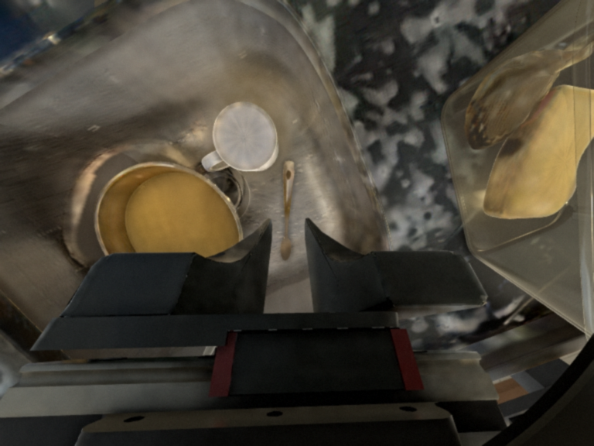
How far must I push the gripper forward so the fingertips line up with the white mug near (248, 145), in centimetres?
Along the tool axis, the white mug near (248, 145) sits beyond the tool tip by 12.9 cm.
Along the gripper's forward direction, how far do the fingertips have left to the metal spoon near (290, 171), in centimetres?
Measured along the approach axis, the fingertips are short of the metal spoon near (290, 171) by 16.6 cm.
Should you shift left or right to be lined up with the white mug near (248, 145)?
To line up with the white mug near (248, 145), the gripper must shift left.
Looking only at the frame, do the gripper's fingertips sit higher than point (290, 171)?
No.
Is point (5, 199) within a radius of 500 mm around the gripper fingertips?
yes
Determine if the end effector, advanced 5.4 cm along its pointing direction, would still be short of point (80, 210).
yes
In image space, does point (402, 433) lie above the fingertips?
No.
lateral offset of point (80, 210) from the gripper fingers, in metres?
The TCP must translate sideways to align with point (80, 210), by 0.331 m left.
